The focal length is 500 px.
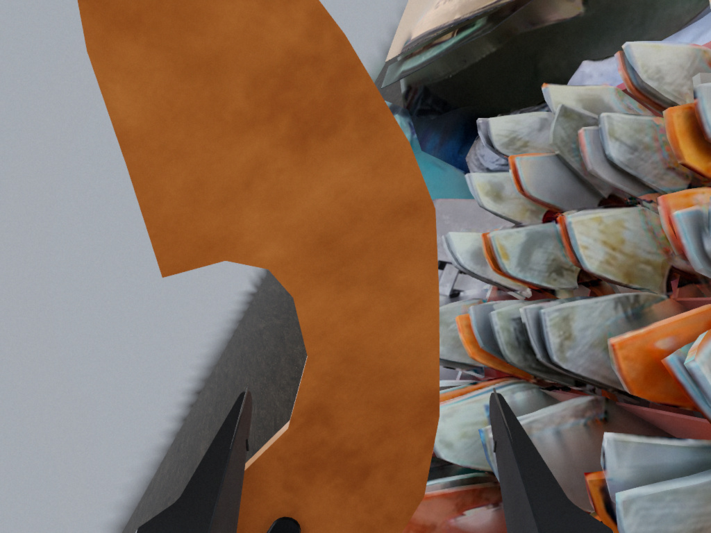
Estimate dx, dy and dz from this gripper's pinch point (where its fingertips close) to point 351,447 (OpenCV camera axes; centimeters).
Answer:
(-0.4, 2.0, 1.7)

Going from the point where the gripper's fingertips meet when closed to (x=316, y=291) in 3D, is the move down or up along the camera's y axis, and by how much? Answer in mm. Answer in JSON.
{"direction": "up", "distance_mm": 23}

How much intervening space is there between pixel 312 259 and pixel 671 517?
16.8 centimetres

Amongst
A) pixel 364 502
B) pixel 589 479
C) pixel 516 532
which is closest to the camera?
pixel 516 532

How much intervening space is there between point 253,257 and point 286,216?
0.042ft

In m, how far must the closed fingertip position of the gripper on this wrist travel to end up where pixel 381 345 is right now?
0.014

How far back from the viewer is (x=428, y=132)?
120.3cm

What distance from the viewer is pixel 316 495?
0.452 ft

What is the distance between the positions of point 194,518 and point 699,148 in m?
0.309

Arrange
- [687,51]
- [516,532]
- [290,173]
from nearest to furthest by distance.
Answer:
[516,532] → [290,173] → [687,51]

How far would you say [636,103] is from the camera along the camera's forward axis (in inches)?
17.78

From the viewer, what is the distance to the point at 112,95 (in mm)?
112

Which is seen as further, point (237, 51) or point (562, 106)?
point (562, 106)

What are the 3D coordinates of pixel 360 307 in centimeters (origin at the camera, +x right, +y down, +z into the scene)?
(0.1, 1.0, 12.5)

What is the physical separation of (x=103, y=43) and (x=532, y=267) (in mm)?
337

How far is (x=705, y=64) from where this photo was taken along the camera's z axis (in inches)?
14.34

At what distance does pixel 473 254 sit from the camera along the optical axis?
43.9 centimetres

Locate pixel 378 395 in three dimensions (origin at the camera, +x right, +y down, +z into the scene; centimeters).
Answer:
(0.6, 3.4, 13.1)

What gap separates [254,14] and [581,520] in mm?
117

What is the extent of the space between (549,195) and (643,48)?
116mm

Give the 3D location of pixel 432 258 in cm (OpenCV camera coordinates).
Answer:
(1.9, -0.2, 12.2)

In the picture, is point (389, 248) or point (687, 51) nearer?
point (389, 248)

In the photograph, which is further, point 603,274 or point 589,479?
point 603,274

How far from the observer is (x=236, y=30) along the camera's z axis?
0.358ft

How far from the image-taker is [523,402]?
36.6 cm

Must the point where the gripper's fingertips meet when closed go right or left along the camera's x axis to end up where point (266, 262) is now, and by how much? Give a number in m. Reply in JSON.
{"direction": "left", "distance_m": 0.025}

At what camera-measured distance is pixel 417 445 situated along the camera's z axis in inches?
5.28
